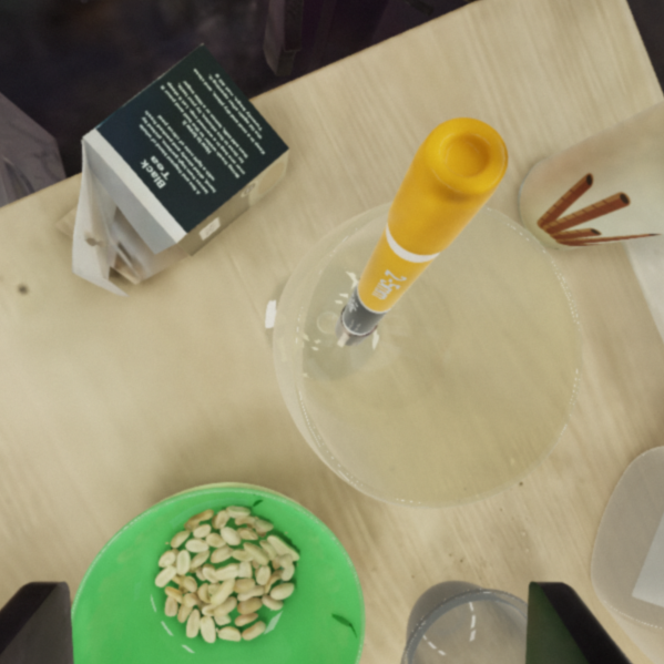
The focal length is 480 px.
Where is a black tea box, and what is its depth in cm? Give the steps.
Position in the image: (173, 190)
Edges: (72, 250), (251, 103)
Size in the image = √((251 - 72)² + (250 - 103)²) = 232 px
Real size ≈ 12.0 cm
Distance from the camera = focal length · real size / size in the image = 480 · 12.0 / 232 = 24.8 cm
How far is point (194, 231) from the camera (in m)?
0.26
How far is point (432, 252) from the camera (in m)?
0.11
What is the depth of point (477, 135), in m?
0.08
